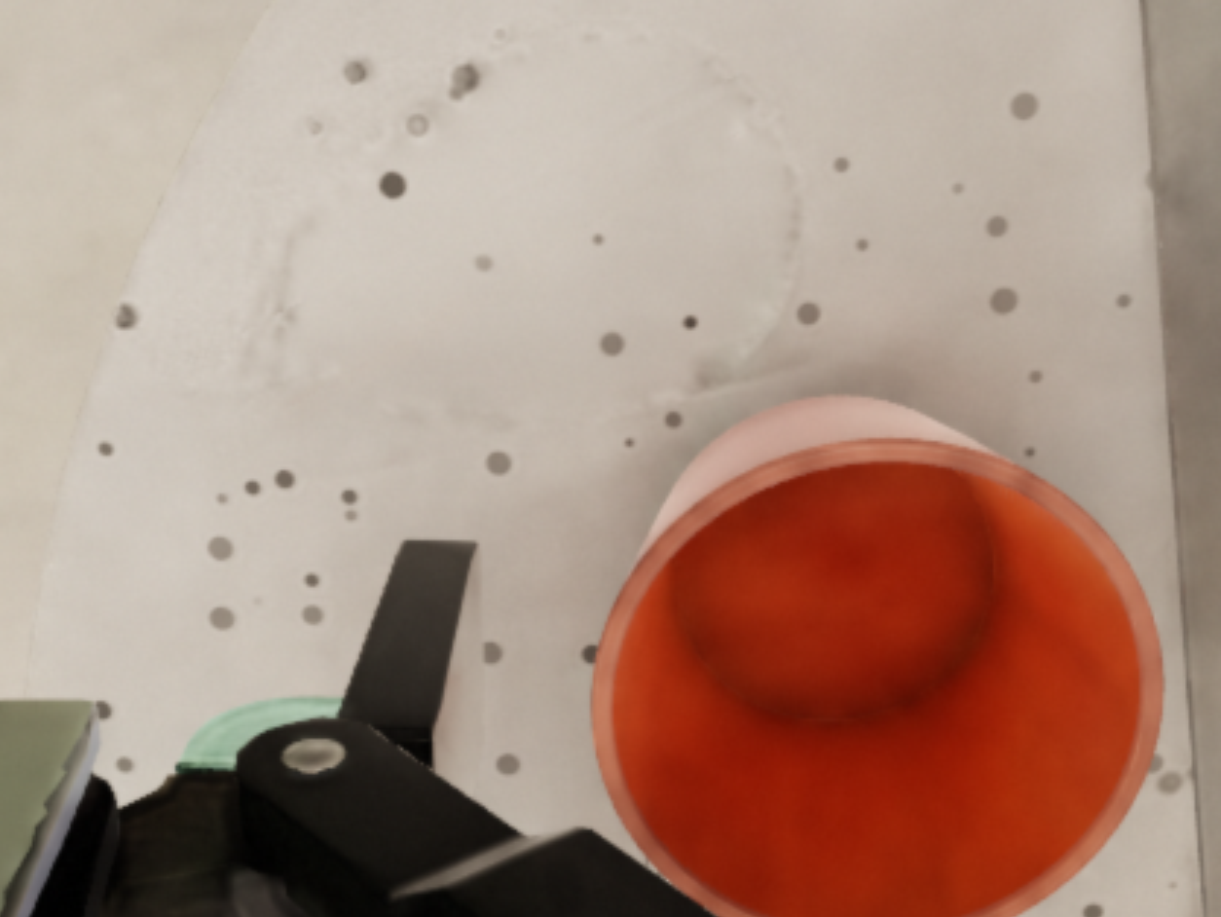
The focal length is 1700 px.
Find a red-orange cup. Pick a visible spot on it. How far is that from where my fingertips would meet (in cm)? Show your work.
Where the fingertips would meet: pixel (925, 571), depth: about 16.7 cm
Red-orange cup: pixel (942, 769), depth: about 20.2 cm
Ahead = object depth - fingertip depth = 20.2 - 16.7 = 3.5 cm
Right of the fingertips: about 1.0 cm
Down from the fingertips: about 2.4 cm
Total distance = sqrt(ahead^2 + right^2 + down^2) = sqrt(3.5^2 + 1.0^2 + 2.4^2) = 4.4 cm
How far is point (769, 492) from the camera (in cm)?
20.6
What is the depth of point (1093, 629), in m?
0.18
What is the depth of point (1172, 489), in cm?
20.7
